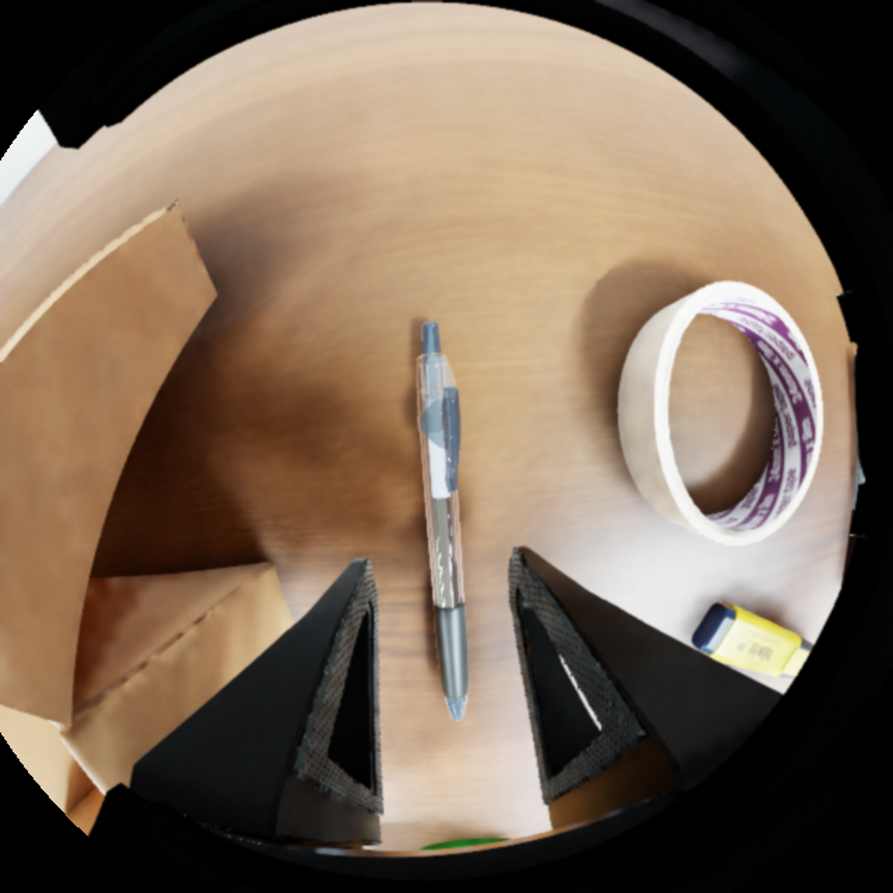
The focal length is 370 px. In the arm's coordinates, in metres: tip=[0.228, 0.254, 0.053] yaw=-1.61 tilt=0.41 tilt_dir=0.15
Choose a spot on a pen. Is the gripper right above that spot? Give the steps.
Pen: pixel (436, 461)
Where the gripper would land: (442, 550)
Offset right in the picture ≈ 0.000 m
Offset up in the picture ≈ 0.028 m
Picture right, in the arm's axes = (cos(yaw), sin(yaw)) = (cos(-1.61), sin(-1.61)) = (-0.039, -0.999)
Picture up, in the arm's axes = (-sin(yaw), cos(yaw)) = (0.999, -0.039)
Move = offset right · picture right + offset up · picture up = 0.000 · (-0.039, -0.999) + 0.028 · (0.999, -0.039) = (0.028, -0.001) m
Goal = tip + move = (0.228, 0.254) + (0.028, -0.001) = (0.256, 0.253) m
Length of the move = √(0.028² + (-0.001)²) = 0.028 m
Lined up (within 0.02 m)? 0.028 ≥ 0.02, so no
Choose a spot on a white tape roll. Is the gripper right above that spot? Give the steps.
White tape roll: pixel (800, 374)
Where the gripper would land: (442, 550)
Offset right in the picture ≈ 0.144 m
Offset up in the picture ≈ 0.051 m
Picture right, in the arm's axes = (cos(yaw), sin(yaw)) = (cos(-1.61), sin(-1.61)) = (-0.039, -0.999)
Picture up, in the arm's axes = (-sin(yaw), cos(yaw)) = (0.999, -0.039)
Move = offset right · picture right + offset up · picture up = 0.144 · (-0.039, -0.999) + 0.051 · (0.999, -0.039) = (0.045, -0.146) m
Goal = tip + move = (0.228, 0.254) + (0.045, -0.146) = (0.273, 0.108) m
Length of the move = √(0.045² + (-0.146)²) = 0.153 m
Lined up (within 0.02 m)? 0.153 ≥ 0.02, so no
